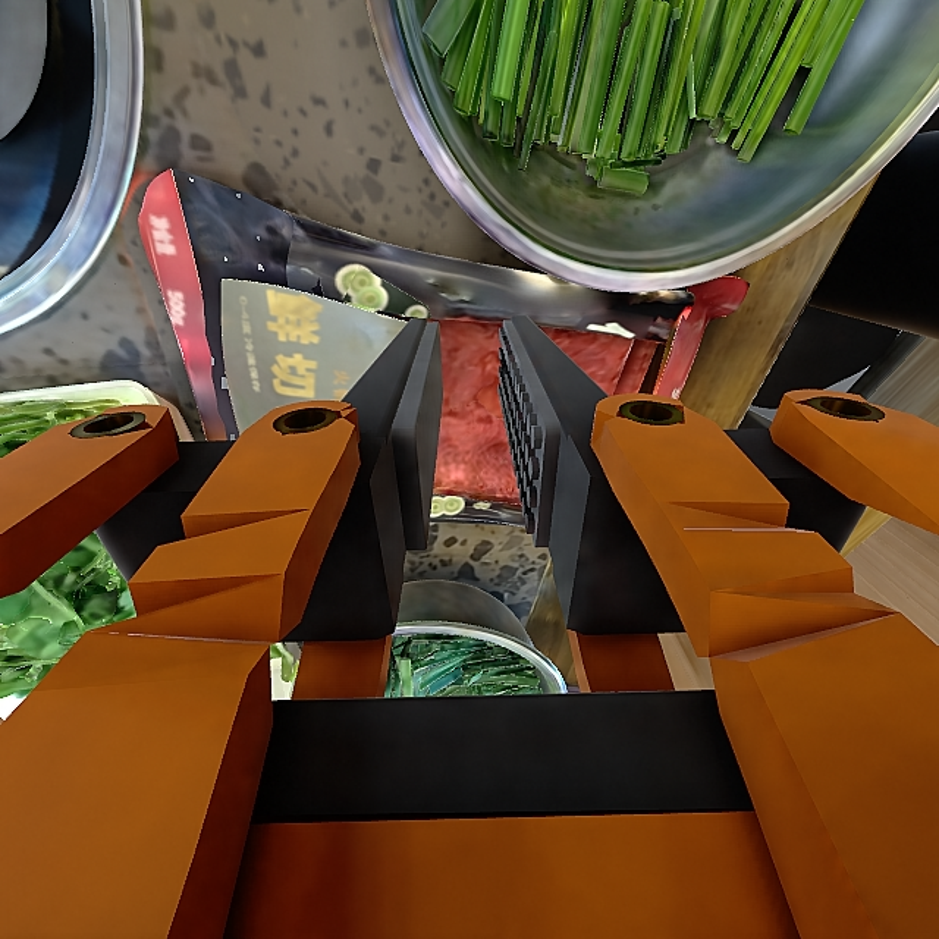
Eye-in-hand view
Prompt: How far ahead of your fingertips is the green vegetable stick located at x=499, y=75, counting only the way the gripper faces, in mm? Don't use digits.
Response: one hundred seventeen millimetres

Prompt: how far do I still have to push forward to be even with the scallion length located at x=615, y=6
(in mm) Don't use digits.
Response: one hundred twenty-nine millimetres

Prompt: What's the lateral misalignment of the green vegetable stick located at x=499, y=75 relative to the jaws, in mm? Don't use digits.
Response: right: fourteen millimetres

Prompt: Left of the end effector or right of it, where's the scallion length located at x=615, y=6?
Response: right

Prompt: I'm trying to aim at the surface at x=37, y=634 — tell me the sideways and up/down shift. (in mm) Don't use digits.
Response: left: two hundred thirty-nine millimetres, down: one hundred sixty-five millimetres

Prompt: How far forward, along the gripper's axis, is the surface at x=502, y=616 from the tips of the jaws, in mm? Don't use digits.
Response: one hundred six millimetres

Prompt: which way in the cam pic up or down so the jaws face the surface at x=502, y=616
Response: down

